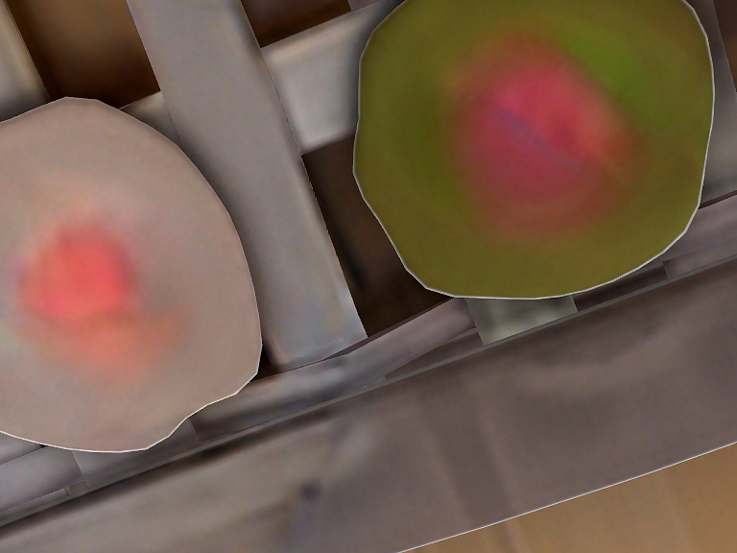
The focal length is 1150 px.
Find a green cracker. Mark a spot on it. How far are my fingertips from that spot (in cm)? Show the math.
Where the fingertips would meet: pixel (360, 419), depth ≈ 10.9 cm
Green cracker: pixel (463, 189), depth ≈ 19.7 cm
Forward = object depth − fingertip depth = 19.7 − 10.9 = 8.8 cm
Right of the fingertips ≈ 2.6 cm
Down from the fingertips ≈ -2.8 cm
Total distance = √(forward² + right² + down²) = √(8.8² + 2.6² + (-2.8)²) = 9.6 cm
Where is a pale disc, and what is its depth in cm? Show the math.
Position in the image: (88, 268)
Opposite edges: (12, 118), (136, 451)
Apparent size = √((136 − 12)² + (451 − 118)²) = 355 px
True size ≈ 6.5 cm
Depth = focal length × true size / apparent size = 1150 × 6.5 / 355 = 21.1 cm
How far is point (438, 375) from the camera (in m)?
0.20
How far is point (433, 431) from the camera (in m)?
0.21
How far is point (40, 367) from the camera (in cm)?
21.1
